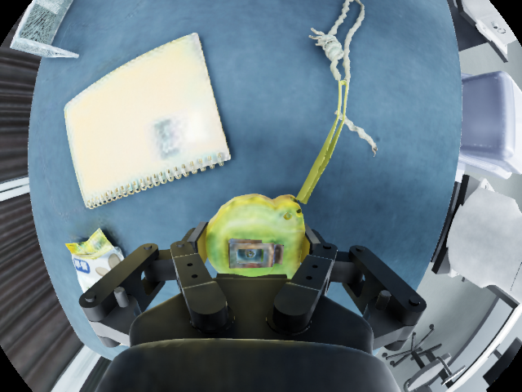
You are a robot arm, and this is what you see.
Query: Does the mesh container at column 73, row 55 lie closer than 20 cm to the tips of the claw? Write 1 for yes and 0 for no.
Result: 0
